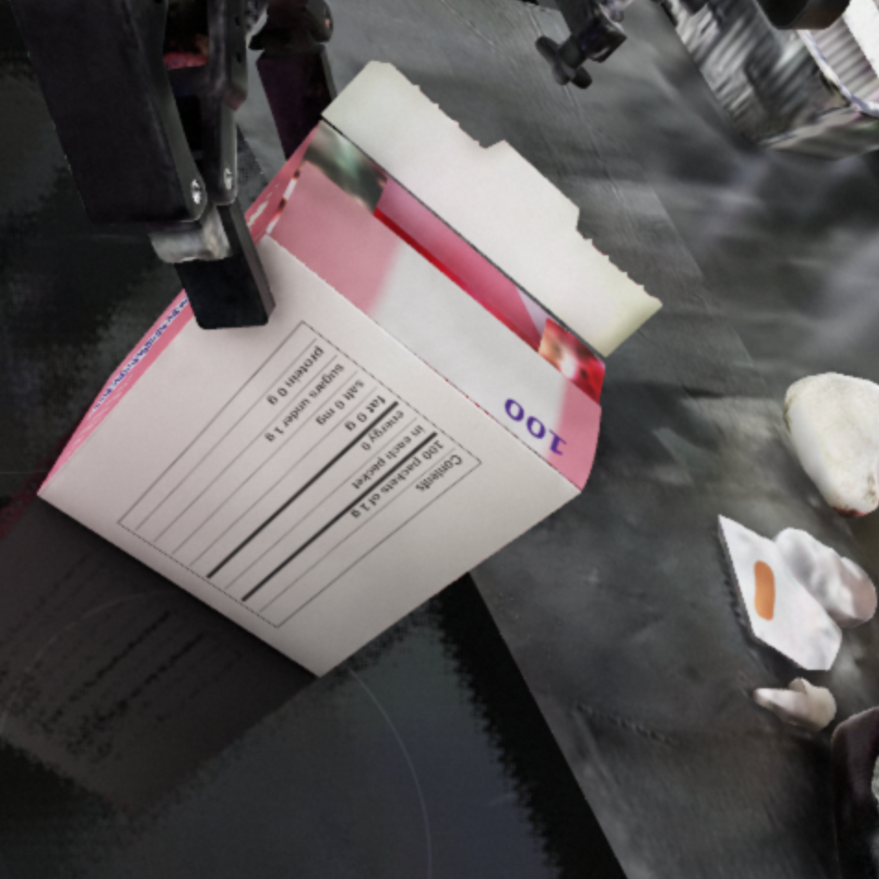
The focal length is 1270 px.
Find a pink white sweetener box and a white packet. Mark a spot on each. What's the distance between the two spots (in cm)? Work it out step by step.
Pink white sweetener box: at (426, 387), depth ≈ 37.5 cm
White packet: at (807, 609), depth ≈ 74.6 cm
Offset in the image plane ≈ 21.6 cm
Depth offset = 74.6 − 37.5 = 37.1 cm
Straight-line distance = √(offset in the image plane² + depth offset²) = √(21.6² + 37.1²) = 42.9 cm
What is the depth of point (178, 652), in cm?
44.9
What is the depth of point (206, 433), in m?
0.405
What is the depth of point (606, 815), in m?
0.566
